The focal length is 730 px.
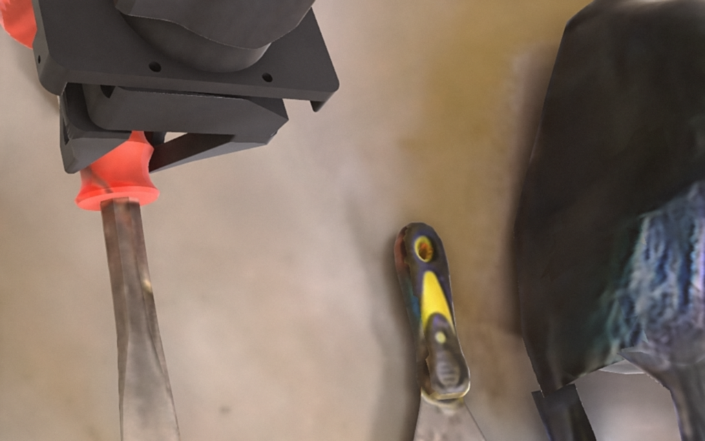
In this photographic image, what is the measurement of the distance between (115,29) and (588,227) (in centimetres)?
29.0

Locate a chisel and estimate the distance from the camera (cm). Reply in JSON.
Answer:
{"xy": [122, 173], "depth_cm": 30.0}

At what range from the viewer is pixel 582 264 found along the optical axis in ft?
1.326

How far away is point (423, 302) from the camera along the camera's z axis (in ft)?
1.393

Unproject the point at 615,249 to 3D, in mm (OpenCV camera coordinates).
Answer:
(140, 16, 390)

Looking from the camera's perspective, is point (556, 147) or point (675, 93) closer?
point (675, 93)

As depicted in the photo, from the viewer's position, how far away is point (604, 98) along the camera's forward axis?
46.6cm

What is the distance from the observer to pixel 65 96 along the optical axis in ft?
0.778

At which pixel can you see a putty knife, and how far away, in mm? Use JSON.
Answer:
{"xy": [437, 388], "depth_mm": 407}

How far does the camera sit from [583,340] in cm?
38.7

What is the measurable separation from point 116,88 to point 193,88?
0.024 m

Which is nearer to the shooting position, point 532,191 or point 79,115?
point 79,115

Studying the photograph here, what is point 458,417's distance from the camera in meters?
0.410

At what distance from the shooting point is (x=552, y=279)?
42.2 centimetres

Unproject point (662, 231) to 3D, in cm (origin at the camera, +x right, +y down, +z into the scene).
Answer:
(16.1, 0.6, 38.0)

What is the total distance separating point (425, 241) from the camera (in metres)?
0.444

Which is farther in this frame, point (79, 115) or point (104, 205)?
point (104, 205)

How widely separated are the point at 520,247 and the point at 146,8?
318 millimetres

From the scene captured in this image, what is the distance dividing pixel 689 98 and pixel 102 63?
1.088 ft
